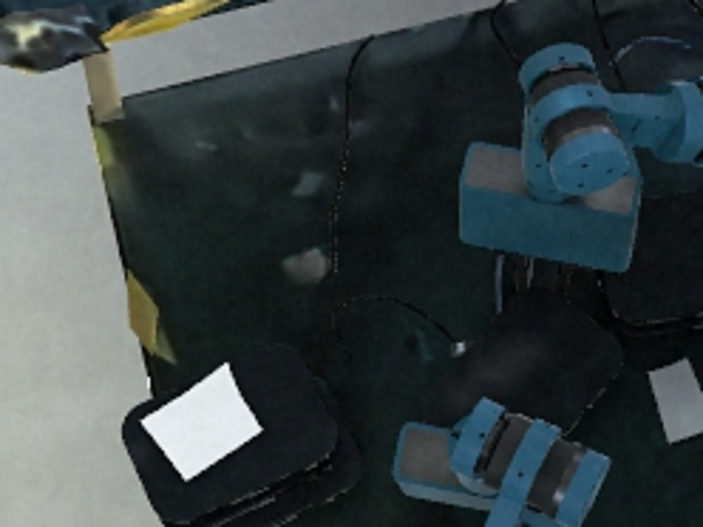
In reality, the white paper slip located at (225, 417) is 0.07 m wide.
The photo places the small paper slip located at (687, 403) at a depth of 2.17 m.
